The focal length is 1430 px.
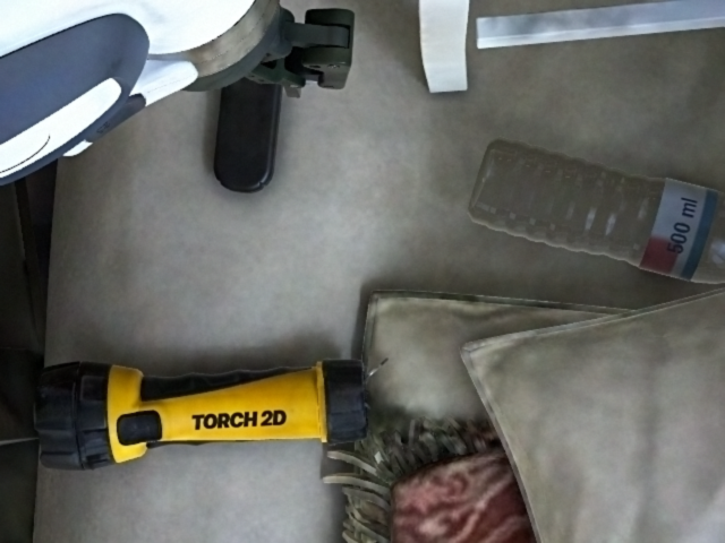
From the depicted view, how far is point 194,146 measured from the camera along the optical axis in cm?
93.4

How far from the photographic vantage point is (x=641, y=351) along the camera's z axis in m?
0.807

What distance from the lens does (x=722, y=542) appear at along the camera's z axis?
2.431ft

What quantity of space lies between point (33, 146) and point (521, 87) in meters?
0.529

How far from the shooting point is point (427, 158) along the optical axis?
0.974m

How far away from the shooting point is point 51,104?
0.480 metres

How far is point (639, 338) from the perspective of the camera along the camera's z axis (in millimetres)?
815

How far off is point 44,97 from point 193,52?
0.326 ft

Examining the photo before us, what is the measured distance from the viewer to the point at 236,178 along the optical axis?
2.996ft

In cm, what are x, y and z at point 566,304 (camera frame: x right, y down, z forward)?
(12.8, 2.1, 90.0)

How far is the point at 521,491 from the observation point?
82.4 centimetres

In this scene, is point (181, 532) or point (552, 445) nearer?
point (552, 445)

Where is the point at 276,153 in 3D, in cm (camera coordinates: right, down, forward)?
(-5.6, -7.7, 93.1)

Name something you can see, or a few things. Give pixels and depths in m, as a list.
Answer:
- white small chair (654, 13): 0.826 m
- water bottle (587, 197): 0.903 m

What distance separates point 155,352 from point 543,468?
272 mm

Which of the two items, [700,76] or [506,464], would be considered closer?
[506,464]

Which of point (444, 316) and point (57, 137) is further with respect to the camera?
point (444, 316)

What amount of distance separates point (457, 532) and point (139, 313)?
0.252m
